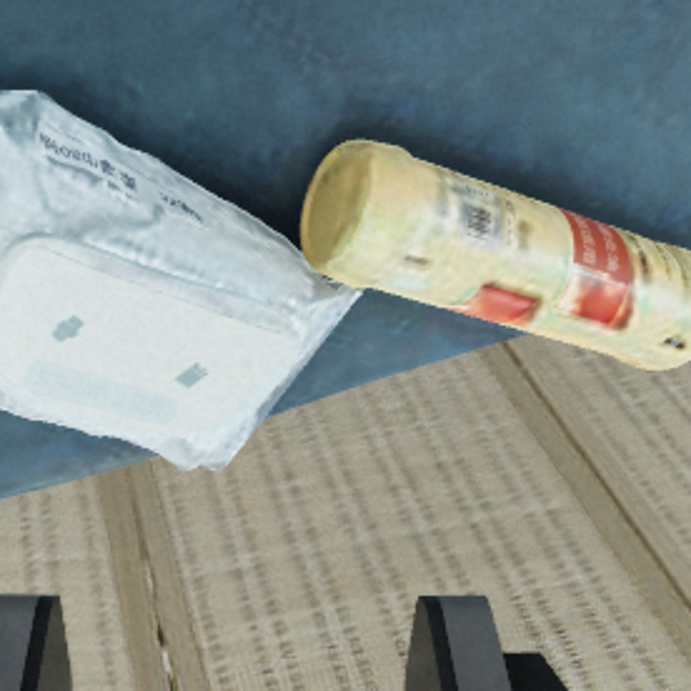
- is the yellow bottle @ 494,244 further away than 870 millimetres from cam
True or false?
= False
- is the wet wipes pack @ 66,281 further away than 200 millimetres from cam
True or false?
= True
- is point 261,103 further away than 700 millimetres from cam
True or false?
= False
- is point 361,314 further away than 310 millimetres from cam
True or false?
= True
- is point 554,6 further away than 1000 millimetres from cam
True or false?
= False
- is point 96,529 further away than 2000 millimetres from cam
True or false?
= False
